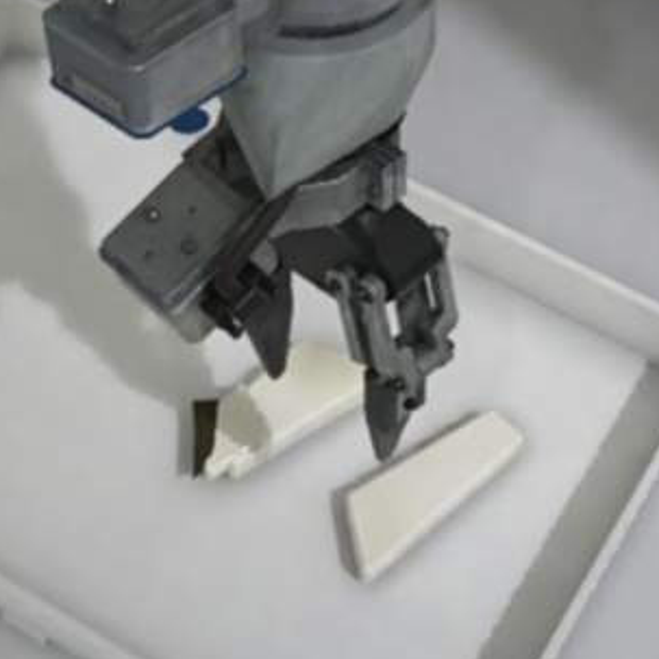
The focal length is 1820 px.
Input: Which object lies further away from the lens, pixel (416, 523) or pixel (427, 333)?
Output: pixel (416, 523)
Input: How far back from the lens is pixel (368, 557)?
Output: 0.769m
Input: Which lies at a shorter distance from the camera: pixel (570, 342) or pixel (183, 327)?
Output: pixel (183, 327)
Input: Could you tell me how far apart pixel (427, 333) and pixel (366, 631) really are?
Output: 0.183m
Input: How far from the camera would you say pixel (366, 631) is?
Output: 0.770m
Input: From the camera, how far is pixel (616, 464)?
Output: 0.811m
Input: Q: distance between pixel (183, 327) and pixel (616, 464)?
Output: 0.295m
